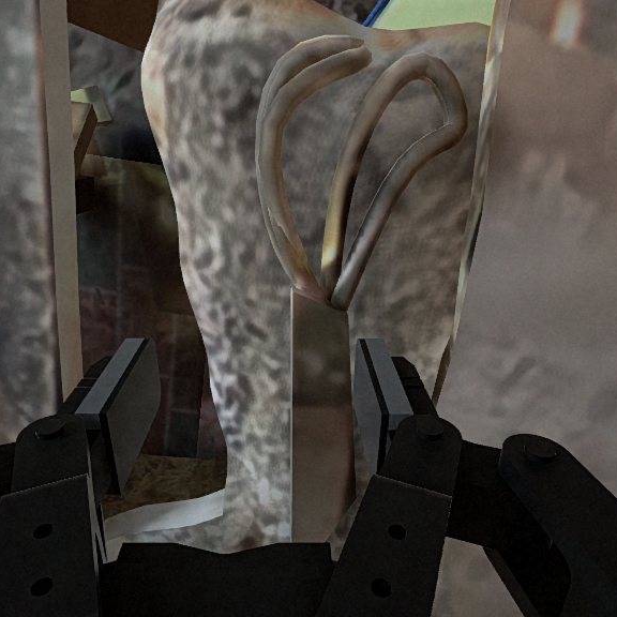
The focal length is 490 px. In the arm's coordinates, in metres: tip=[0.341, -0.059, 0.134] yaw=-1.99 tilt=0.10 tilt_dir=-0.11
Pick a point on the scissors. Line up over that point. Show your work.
Scissors: at (326, 380)
Going straight down, the gripper lands at: (273, 291)
Gap right in the picture ≈ 0.023 m
Gap up in the picture ≈ -0.032 m
Picture right, in the arm's axes = (cos(yaw), sin(yaw)) = (cos(-1.99), sin(-1.99)) = (-0.407, -0.913)
Picture up, in the arm's axes = (-sin(yaw), cos(yaw)) = (0.913, -0.407)
Move = gap right * picture right + gap up * picture up = 0.023 * (-0.407, -0.913) + (-0.032) * (0.913, -0.407) = (-0.039, -0.008) m
Goal = tip + move = (0.341, -0.059) + (-0.039, -0.008) = (0.302, -0.067) m
Distance to move = sqrt((-0.039)^2 + (-0.008)^2) = 0.040 m
Lined up before the move (within 0.02 m)? 0.040 >= 0.02, so no
